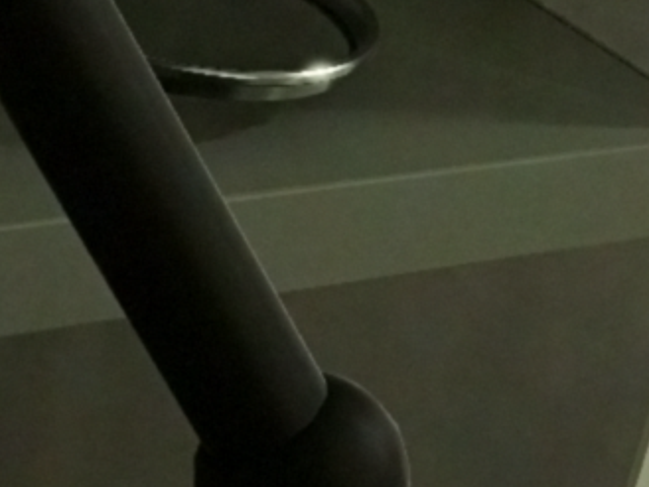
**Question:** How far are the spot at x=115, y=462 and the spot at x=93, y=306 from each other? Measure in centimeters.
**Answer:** 54.7

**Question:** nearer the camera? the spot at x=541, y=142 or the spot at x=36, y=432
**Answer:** spot at x=541, y=142

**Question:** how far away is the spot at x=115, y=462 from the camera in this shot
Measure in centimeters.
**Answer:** 121.2

